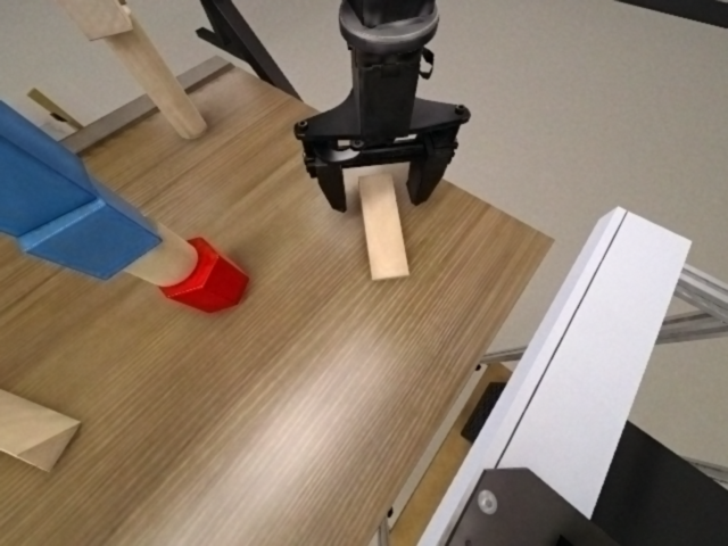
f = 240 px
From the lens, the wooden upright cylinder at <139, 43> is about 7.3 inches away.
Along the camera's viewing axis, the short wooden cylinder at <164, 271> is 5.1 inches out.
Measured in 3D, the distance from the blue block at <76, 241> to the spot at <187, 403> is 4.5 inches.
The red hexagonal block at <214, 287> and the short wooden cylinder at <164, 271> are 1.1 inches apart.
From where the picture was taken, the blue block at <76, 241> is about 3.7 inches away.
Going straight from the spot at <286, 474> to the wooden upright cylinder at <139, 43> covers 12.8 inches.
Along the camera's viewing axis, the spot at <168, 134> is 10.2 inches out.
